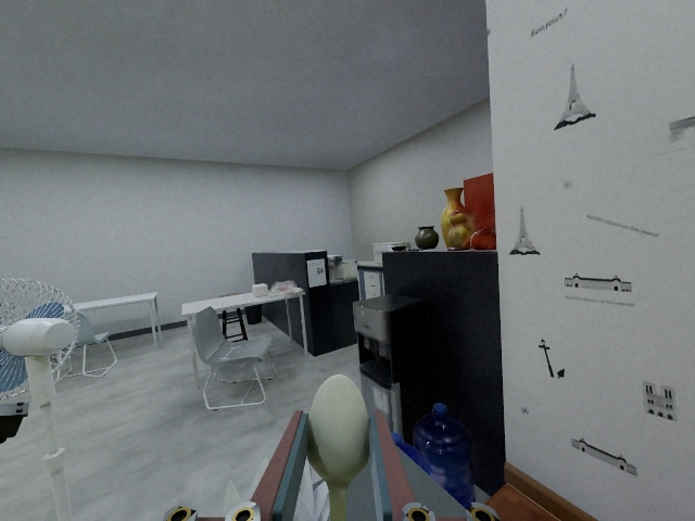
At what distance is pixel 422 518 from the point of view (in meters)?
0.080

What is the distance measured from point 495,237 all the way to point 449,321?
48.3cm

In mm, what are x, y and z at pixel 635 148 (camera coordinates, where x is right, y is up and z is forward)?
(826, 322, 787)

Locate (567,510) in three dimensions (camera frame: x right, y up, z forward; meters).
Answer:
(0.818, -0.931, 1.022)

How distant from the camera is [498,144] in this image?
3.655 feet

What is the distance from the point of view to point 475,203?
4.569ft

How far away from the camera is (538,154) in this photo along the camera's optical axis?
999 mm

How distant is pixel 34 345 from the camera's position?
88.2 centimetres

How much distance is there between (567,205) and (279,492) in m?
1.177

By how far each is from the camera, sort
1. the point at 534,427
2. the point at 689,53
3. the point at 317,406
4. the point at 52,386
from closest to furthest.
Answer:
the point at 317,406
the point at 689,53
the point at 52,386
the point at 534,427

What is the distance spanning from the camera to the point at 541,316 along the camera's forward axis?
1045 millimetres

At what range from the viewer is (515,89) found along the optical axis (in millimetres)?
1041

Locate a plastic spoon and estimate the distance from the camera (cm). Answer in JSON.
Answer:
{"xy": [342, 399], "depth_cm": 14.1}

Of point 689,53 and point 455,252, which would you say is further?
point 455,252

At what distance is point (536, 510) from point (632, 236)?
110.6cm

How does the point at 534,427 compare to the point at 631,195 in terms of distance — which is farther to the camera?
the point at 534,427

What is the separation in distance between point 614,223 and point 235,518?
115.8 centimetres

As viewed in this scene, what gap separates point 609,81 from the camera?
81.9cm
